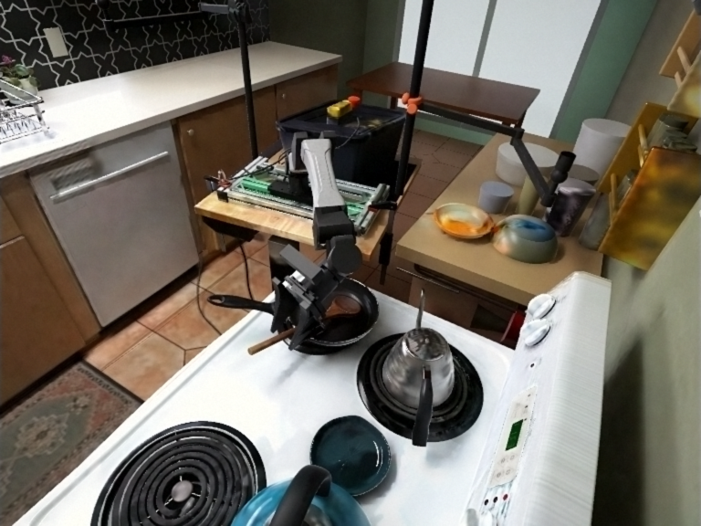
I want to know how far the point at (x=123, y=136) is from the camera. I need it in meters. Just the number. 1.61
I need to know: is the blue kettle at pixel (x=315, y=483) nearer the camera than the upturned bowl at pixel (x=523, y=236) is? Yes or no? yes
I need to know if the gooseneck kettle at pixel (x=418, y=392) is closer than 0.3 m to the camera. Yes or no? no
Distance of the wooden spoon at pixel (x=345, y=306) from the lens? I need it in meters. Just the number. 0.91
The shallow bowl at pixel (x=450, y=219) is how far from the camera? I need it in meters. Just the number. 1.25
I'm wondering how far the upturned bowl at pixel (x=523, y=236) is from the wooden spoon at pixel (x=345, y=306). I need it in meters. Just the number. 0.55
